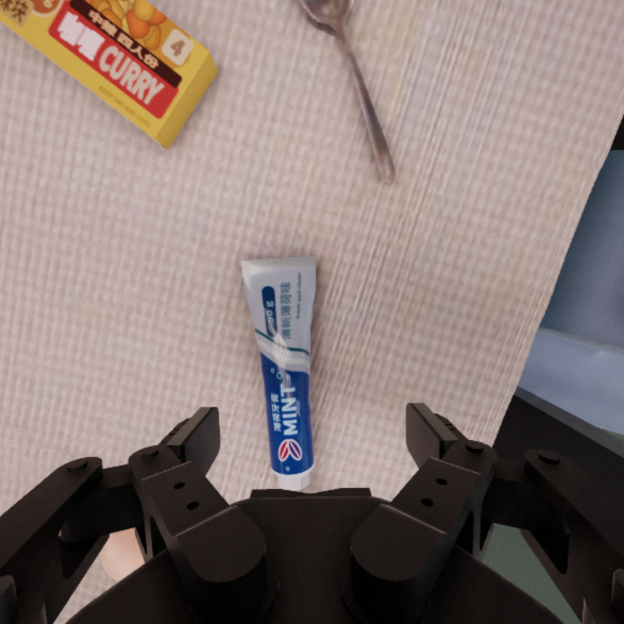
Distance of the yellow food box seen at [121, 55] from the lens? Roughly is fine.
roughly 22 cm
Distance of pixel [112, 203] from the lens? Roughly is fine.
roughly 25 cm
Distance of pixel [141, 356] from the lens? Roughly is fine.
roughly 26 cm
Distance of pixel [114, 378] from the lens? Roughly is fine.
roughly 26 cm
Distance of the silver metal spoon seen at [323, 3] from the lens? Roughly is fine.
roughly 23 cm
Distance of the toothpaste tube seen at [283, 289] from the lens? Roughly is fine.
roughly 23 cm
